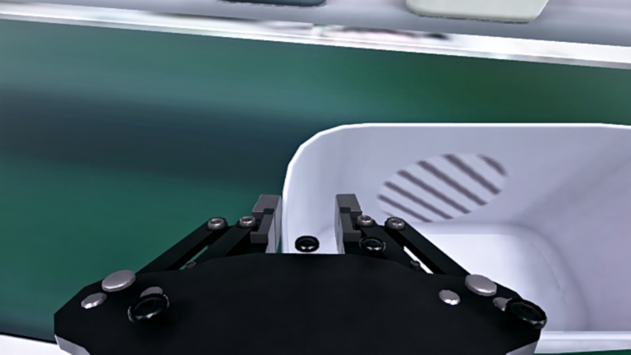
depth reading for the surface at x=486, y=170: 18.3 cm
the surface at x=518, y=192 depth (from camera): 20.2 cm
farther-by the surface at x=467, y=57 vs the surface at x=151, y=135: 8.3 cm
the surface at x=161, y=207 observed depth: 25.6 cm
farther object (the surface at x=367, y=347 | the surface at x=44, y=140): the surface at x=44, y=140
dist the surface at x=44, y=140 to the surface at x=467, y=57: 50.5 cm
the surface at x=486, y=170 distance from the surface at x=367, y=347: 17.1 cm
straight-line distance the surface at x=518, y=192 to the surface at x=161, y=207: 28.2 cm
